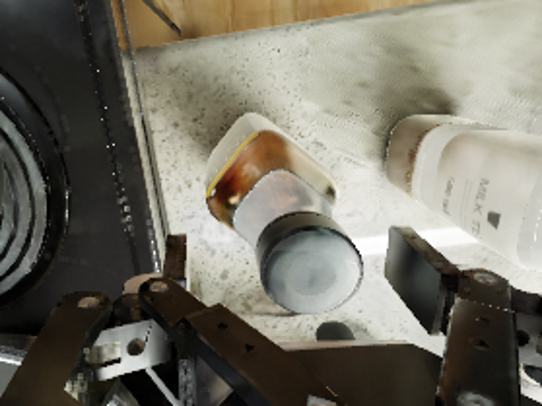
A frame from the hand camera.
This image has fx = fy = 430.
Distance, the spot at x=199, y=82 to the drink bottle near x=502, y=171? Round it. Reply in plain English.
Answer: Taking depth into account, the spot at x=199, y=82 and the drink bottle near x=502, y=171 are 8 inches apart.
What's the spatial distance between the brown syrup bottle near x=239, y=185 and the spot at x=203, y=399? Round it. Reply in plain English.
Answer: The estimated distance from the spot at x=203, y=399 to the brown syrup bottle near x=239, y=185 is 6 inches.
At what distance from the camera does the spot at x=8, y=216 appear? Round it. Reply in plain English.
Answer: The camera sees the spot at x=8, y=216 at a depth of 11 inches.
So is the drink bottle near x=502, y=171 further from the camera than 4 inches, would you say? Answer yes or no.
Answer: yes
